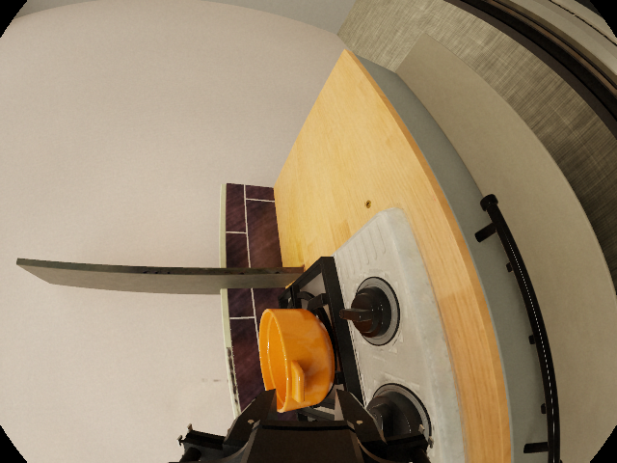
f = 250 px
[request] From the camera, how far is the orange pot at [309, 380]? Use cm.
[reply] 15.6 centimeters
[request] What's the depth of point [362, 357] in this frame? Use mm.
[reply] 177 millimeters
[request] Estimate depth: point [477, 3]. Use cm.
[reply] 10.3 centimeters
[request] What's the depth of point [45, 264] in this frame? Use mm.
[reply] 192 millimeters
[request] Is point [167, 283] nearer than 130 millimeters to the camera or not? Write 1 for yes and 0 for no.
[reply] 0
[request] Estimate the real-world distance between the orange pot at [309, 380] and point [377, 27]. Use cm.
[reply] 186.2 centimeters
